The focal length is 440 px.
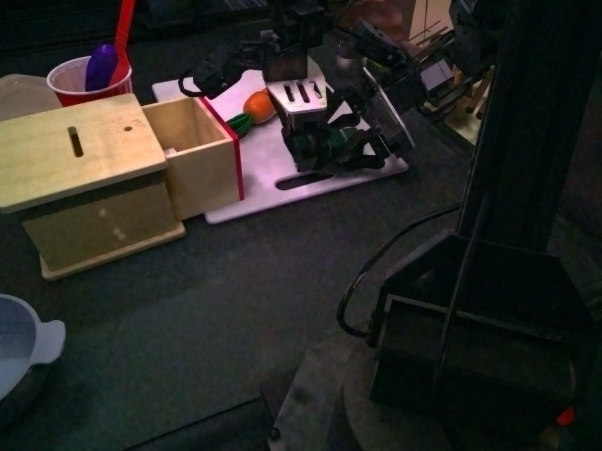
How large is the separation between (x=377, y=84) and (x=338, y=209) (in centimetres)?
15.9

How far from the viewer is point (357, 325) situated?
38.1cm

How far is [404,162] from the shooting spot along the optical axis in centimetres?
59.9

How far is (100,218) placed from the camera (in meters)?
0.443

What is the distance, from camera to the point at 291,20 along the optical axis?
43.0cm

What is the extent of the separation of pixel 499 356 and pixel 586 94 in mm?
128

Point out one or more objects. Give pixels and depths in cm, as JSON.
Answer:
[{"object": "wooden box", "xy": [122, 200], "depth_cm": 44.2}, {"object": "purple utensil", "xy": [108, 63], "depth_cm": 49.6}]

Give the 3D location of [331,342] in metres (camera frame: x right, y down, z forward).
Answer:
(0.026, 0.098, 0.369)

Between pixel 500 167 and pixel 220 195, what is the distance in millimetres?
359

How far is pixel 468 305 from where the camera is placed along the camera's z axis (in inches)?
8.39

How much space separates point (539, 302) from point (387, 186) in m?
0.378

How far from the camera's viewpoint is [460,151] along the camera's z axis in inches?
24.83

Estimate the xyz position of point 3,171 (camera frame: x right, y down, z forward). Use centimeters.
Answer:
(-28.0, -5.1, 41.4)

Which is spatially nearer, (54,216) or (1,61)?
(54,216)

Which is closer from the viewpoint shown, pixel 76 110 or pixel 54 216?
pixel 54 216

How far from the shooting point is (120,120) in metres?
0.477

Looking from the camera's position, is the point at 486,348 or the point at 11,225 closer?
the point at 486,348

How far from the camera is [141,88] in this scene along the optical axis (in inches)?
29.40
